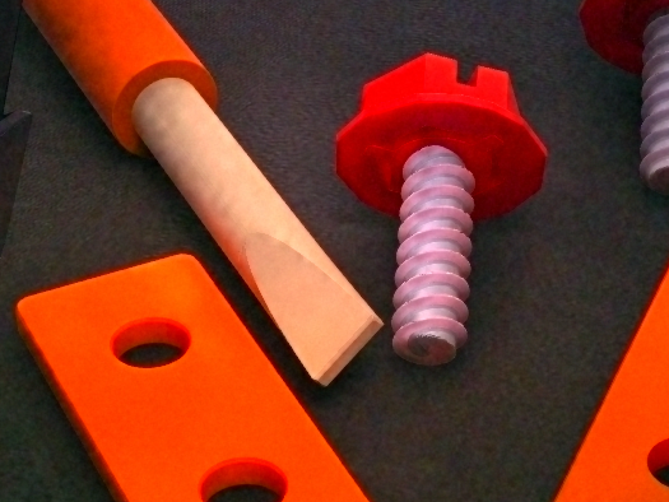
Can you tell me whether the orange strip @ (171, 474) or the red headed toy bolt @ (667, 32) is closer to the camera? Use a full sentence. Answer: From the camera's viewpoint, the closer of the orange strip @ (171, 474) and the red headed toy bolt @ (667, 32) is the orange strip.
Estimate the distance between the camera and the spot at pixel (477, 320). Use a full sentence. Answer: In camera coordinates, the spot at pixel (477, 320) has a depth of 344 mm.
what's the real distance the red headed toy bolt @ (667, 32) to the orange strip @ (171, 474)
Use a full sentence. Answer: Taking depth into account, the red headed toy bolt @ (667, 32) and the orange strip @ (171, 474) are 127 mm apart.
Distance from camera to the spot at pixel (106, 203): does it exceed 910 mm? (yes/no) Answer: No
